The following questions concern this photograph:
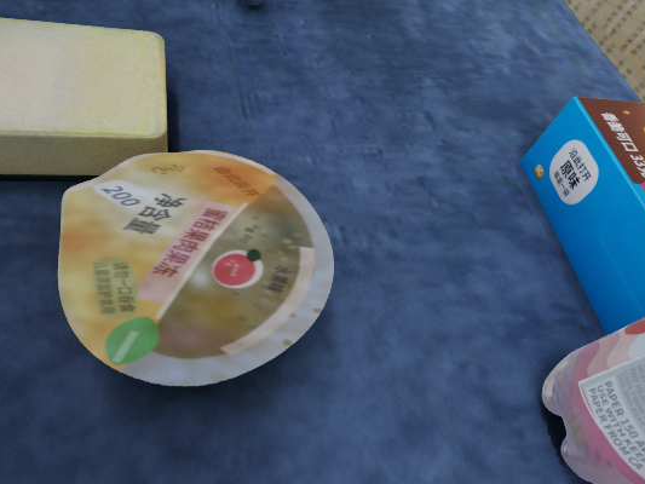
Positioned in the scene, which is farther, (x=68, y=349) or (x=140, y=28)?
(x=140, y=28)

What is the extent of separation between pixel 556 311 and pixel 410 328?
3.41 inches

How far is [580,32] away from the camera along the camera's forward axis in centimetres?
43.0

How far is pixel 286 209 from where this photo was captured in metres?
0.200

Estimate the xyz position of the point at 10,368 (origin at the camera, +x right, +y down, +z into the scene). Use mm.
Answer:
(-114, 46, 178)

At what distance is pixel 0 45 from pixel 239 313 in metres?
0.167

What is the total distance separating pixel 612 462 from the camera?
0.185 meters

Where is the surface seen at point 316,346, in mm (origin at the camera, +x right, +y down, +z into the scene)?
(-3, 46, 212)

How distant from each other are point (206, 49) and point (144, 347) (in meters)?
0.206

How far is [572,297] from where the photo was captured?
0.868ft

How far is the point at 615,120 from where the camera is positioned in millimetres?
266

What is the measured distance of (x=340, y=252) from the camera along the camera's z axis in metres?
0.242

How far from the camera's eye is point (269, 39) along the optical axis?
0.315 m

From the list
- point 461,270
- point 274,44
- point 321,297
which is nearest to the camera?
point 321,297

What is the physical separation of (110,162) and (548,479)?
0.237 meters

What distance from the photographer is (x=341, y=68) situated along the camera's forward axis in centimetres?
31.8

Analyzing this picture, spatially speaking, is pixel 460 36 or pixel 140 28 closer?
pixel 140 28
